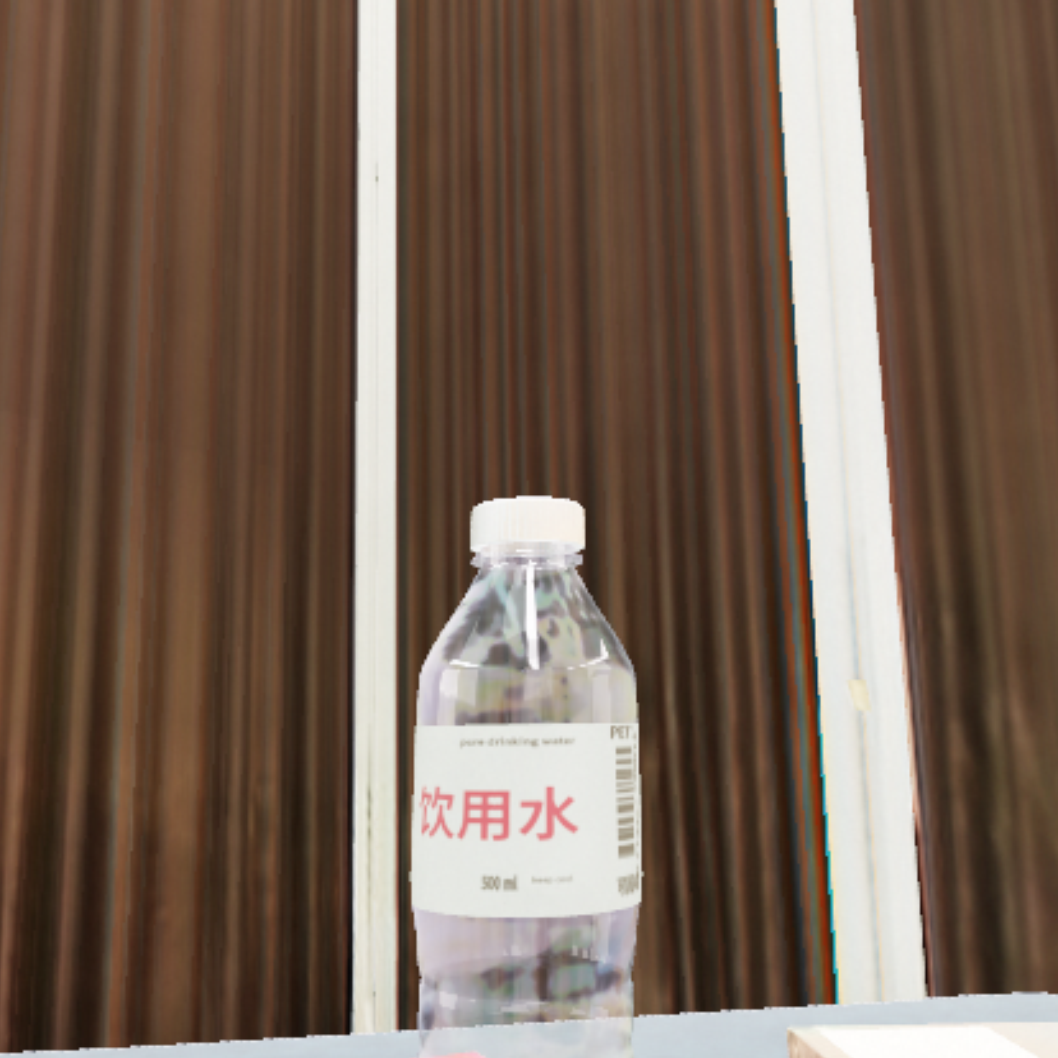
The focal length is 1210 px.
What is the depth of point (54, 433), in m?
0.983
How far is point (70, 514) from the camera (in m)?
0.983
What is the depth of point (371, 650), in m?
1.207
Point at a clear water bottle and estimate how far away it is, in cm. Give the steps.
Location: (560, 796)
Endpoints: (414, 802), (638, 802)
Apparent size = 638 − 414 = 224 px
Actual size ≈ 5.7 cm
Depth = focal length × actual size ÷ apparent size = 1210 × 5.7 ÷ 224 = 30.8 cm
